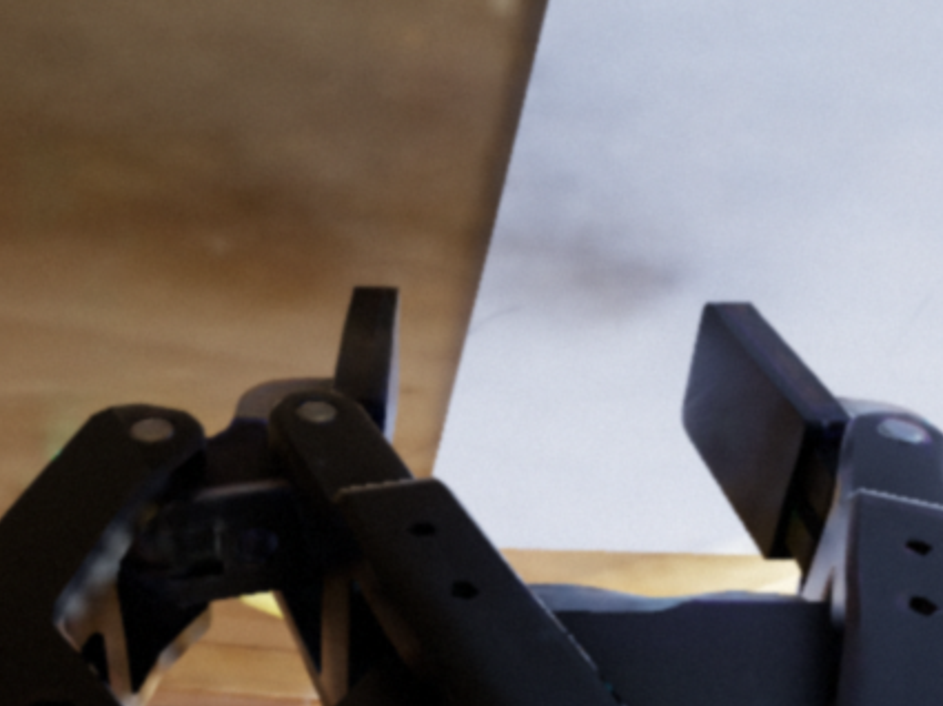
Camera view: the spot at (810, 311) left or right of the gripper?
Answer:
Right.
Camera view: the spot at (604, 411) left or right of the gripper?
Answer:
Right.
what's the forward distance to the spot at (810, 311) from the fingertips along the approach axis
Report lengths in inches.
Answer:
0.4 inches.
